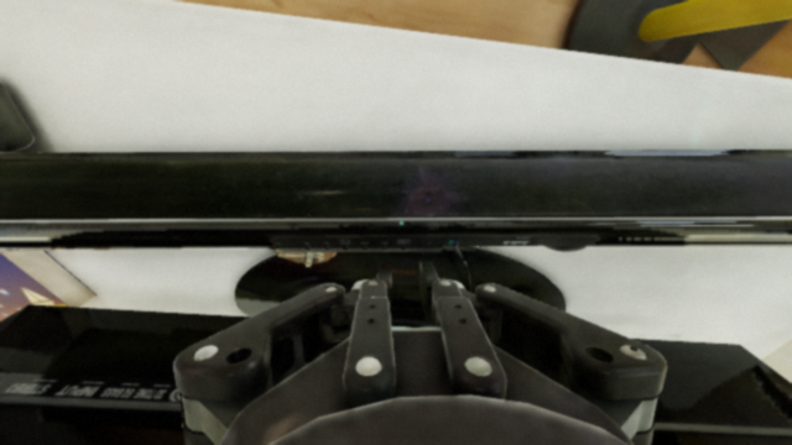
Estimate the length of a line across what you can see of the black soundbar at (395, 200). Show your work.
Physical size ≈ 7.4 cm
Opposite edges: (395, 151), (396, 252)
Size in pixels = √((396 - 395)² + (252 - 151)²) = 101 px
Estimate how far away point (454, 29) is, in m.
0.67
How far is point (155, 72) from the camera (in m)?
0.18
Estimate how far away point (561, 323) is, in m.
0.08
